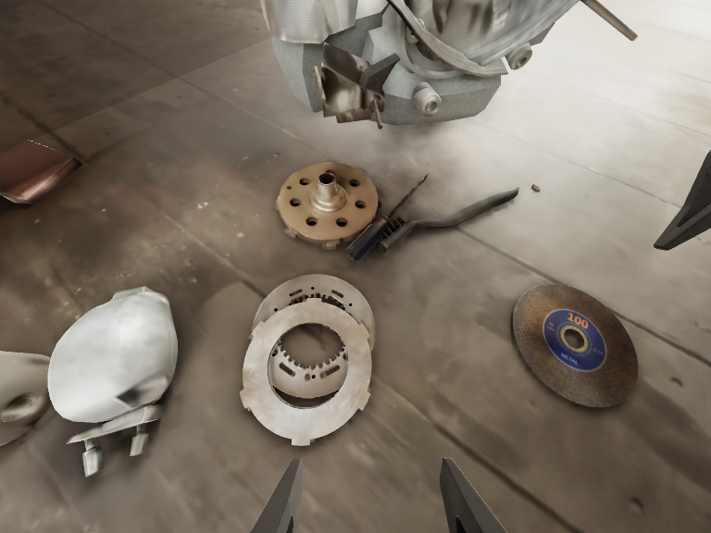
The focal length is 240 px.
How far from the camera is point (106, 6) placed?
439 mm

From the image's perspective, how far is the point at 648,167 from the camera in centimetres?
30.0

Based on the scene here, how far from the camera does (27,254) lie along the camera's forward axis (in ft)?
0.723

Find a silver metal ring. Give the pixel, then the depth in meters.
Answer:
(271, 329), 0.191 meters

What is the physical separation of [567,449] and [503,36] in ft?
1.158

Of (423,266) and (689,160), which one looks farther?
(689,160)

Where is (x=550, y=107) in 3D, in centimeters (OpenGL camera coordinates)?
(28.5, 23.2, -34.8)

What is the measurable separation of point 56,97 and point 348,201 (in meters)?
0.431

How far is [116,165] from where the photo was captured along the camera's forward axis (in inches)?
10.68

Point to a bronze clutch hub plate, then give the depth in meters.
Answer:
(326,179), 0.235 meters

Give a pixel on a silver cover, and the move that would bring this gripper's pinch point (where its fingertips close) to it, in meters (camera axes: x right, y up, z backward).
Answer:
(127,365), offset (-0.142, 0.020, -0.049)

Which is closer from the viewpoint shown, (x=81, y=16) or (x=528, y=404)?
(x=528, y=404)

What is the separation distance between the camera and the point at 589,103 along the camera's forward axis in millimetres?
357

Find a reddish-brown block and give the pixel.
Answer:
(38, 167)

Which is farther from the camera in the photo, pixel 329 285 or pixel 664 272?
pixel 664 272

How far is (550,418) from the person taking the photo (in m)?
0.177

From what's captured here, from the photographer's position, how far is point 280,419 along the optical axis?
16.5 centimetres

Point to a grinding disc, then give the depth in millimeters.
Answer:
[555, 365], 190 millimeters

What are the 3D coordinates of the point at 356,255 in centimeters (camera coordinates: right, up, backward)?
(0.1, 1.0, -21.5)

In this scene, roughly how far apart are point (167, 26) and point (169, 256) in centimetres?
47.6

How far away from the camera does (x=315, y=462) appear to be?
0.161 m

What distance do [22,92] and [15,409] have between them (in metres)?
0.435
